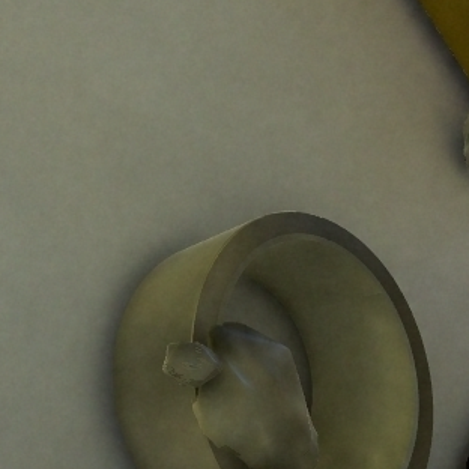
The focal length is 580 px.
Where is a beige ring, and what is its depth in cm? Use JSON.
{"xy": [230, 382], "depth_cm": 14.7}
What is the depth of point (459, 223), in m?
0.314
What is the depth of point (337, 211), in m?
0.266
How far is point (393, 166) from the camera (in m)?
0.300
